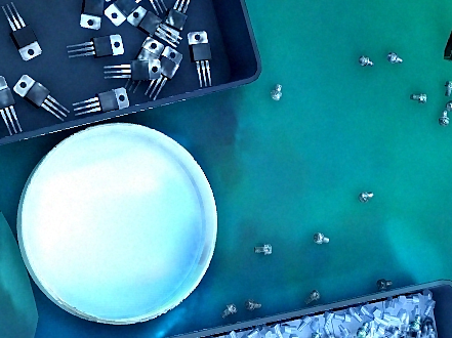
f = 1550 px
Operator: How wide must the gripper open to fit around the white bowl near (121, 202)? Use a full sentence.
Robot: A gripper closing on the white bowl near (121, 202) needs an opening of about 0.100 m.
